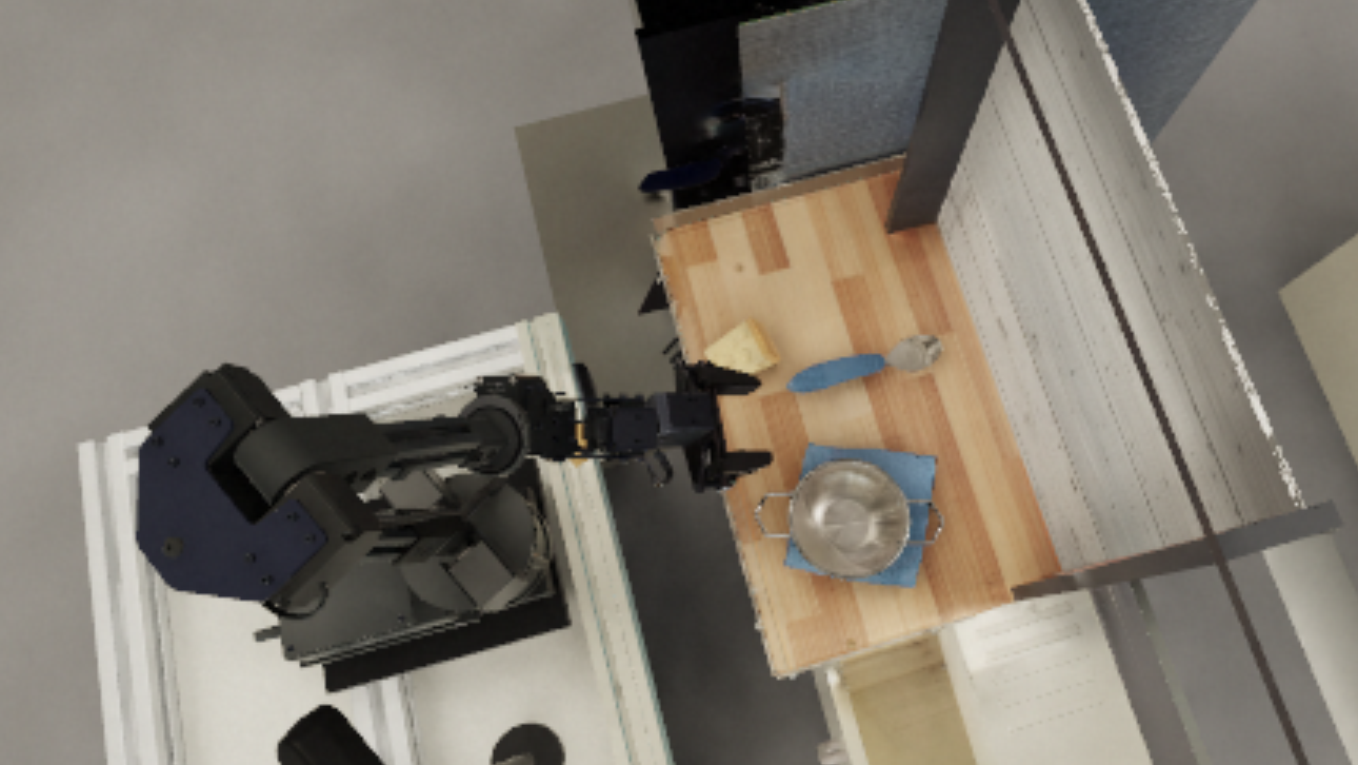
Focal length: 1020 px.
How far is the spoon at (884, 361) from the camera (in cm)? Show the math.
True size ~ 13.3 cm
Edges: (790, 389), (940, 346)
Size in the image = sqrt((940 - 790)**2 + (389 - 346)**2) = 156 px
Depth = focal length * true size / size in the image = 1020 * 13.3 / 156 = 87.0 cm
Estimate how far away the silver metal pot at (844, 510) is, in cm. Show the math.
True size ~ 9.2 cm
Edges: (817, 568), (880, 470)
Size in the image = sqrt((880 - 817)**2 + (568 - 470)**2) = 117 px
Depth = focal length * true size / size in the image = 1020 * 9.2 / 117 = 80.2 cm
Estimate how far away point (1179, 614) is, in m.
1.30
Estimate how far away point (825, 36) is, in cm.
73.8
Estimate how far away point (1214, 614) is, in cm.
130.0
